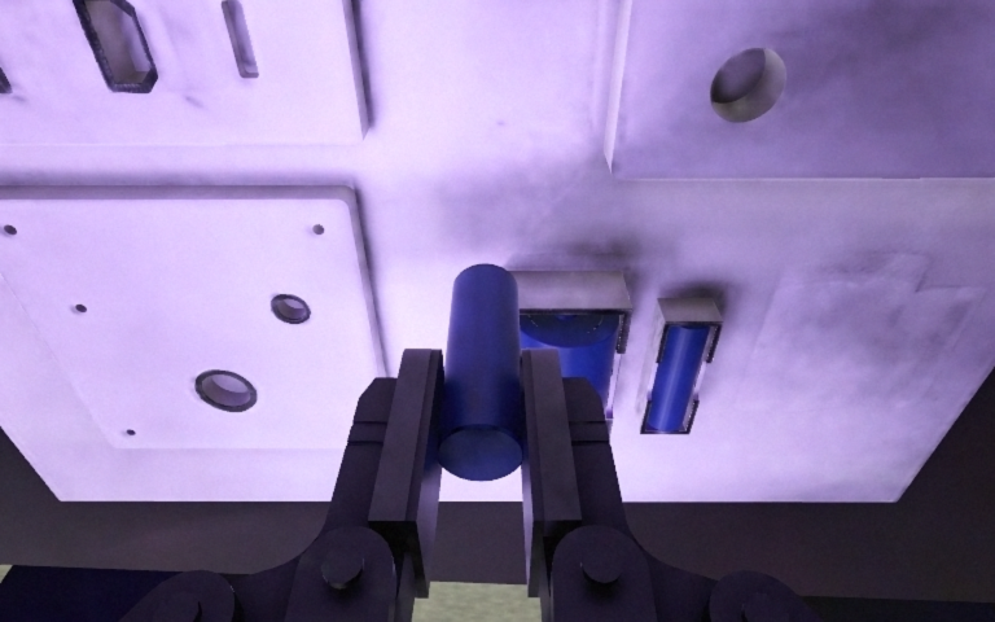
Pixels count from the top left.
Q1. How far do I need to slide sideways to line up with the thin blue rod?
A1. right: 2.6 inches

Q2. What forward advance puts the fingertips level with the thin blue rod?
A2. 2.6 inches

